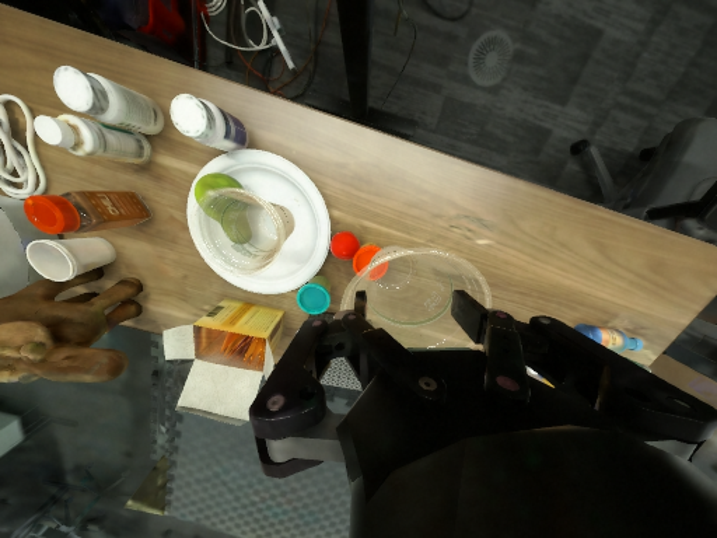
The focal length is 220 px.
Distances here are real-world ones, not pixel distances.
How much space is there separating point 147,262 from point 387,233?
1.371ft

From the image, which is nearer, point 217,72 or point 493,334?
point 493,334

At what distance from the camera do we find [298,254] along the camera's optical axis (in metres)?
0.363

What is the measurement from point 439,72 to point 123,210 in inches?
57.54

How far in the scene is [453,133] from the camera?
1.218 m

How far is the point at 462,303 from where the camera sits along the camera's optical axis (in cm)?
14.6

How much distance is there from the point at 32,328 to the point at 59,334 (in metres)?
0.025

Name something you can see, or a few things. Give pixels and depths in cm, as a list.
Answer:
- slim white bottle [88,138]: 24.7 cm
- red lid spice bottle [114,213]: 29.6 cm
- power strip [276,30]: 106.0 cm
- clear cup [228,238]: 27.2 cm
- yellow open carton box [223,385]: 33.7 cm

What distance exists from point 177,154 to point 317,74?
119.6 centimetres

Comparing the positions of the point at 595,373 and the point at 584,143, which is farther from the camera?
the point at 584,143

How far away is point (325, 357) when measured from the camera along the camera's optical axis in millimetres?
115

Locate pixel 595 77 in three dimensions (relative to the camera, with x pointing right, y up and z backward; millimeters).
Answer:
(1228, 989, -1118)

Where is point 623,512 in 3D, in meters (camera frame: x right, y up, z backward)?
(0.033, -0.030, -0.027)

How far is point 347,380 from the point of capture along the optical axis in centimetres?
37.3

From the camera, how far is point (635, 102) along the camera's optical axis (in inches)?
45.22

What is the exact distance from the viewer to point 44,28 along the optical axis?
10.85 inches

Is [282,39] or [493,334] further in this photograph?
[282,39]

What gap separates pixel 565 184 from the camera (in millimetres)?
1287
